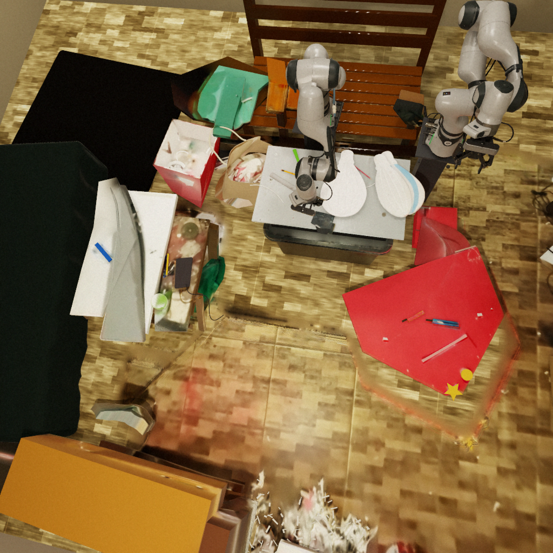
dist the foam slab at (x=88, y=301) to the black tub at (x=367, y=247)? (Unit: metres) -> Around 1.51 m, point to point.
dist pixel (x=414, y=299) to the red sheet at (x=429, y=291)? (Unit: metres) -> Around 0.10 m, point to point.
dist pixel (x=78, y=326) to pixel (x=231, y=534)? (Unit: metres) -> Around 1.54 m, point to point.
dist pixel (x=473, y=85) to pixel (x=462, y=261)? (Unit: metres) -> Around 1.04 m, point to point.
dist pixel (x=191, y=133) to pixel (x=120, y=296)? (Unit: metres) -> Around 1.21 m, point to point.
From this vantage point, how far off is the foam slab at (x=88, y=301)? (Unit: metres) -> Roughly 2.24 m.
